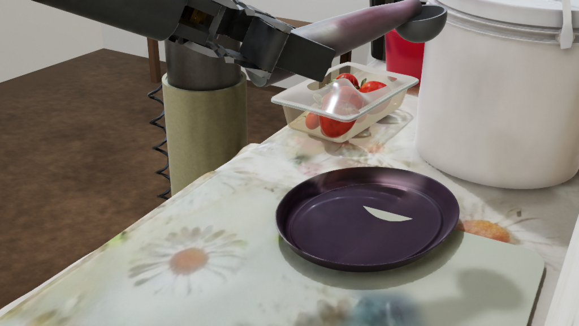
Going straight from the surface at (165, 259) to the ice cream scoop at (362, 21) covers 24 cm.
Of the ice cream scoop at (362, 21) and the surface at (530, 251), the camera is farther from the surface at (530, 251).
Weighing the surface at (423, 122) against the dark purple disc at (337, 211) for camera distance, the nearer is the dark purple disc at (337, 211).
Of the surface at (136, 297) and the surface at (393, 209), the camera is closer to the surface at (136, 297).
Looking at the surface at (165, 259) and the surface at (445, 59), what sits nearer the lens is the surface at (165, 259).
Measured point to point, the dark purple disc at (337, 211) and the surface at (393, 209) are 5 cm apart.
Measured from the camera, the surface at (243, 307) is 43 cm away.
